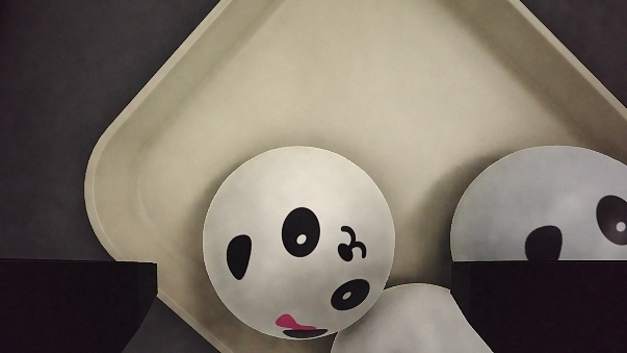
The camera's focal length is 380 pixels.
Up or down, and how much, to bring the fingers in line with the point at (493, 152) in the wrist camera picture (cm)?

Nudge it 3.1 cm up.

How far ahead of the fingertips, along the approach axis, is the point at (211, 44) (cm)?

About 3.8 cm, forward only.

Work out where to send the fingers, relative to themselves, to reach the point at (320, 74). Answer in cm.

That's 0.8 cm right, 6.2 cm up and 4.7 cm forward.

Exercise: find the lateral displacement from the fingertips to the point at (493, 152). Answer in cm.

It comes to 7.8 cm right.

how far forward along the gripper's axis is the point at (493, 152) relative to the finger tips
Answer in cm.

Approximately 4.7 cm.

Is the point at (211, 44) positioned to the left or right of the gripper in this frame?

The answer is left.

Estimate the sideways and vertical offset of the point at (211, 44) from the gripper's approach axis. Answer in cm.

The sideways and vertical offset from the gripper's axis to the point at (211, 44) is 3.3 cm left and 7.2 cm up.

